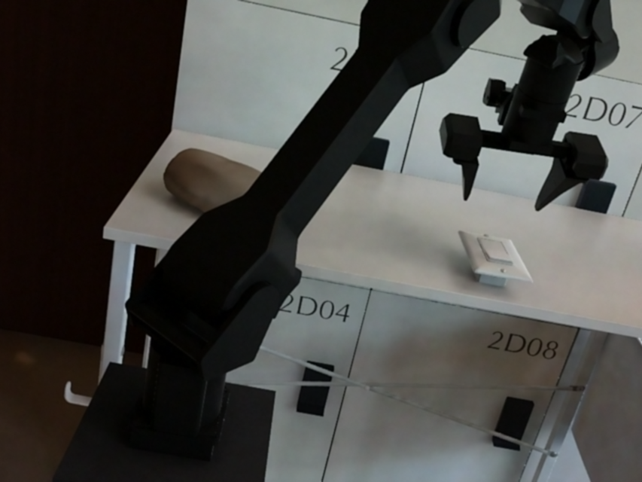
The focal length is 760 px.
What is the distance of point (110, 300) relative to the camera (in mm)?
903

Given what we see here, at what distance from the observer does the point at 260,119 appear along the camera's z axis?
3.995ft

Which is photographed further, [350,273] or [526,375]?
[526,375]

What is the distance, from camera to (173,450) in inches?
21.48

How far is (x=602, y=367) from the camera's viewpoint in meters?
1.32

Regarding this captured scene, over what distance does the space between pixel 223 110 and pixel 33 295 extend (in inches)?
36.89

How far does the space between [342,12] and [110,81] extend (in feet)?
2.34

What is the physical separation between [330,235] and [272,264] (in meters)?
0.45

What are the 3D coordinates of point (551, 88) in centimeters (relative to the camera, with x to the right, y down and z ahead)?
(24.0, -15.9, 79.5)

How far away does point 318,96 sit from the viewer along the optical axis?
1201mm

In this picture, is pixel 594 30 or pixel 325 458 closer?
pixel 594 30

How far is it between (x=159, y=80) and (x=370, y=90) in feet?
3.94

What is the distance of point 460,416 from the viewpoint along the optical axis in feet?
4.73

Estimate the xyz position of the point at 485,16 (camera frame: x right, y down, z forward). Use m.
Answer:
(0.125, -0.171, 0.580)

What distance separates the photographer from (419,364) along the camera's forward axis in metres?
1.40

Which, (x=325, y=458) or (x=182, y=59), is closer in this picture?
(x=182, y=59)

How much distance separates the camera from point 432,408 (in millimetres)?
1437
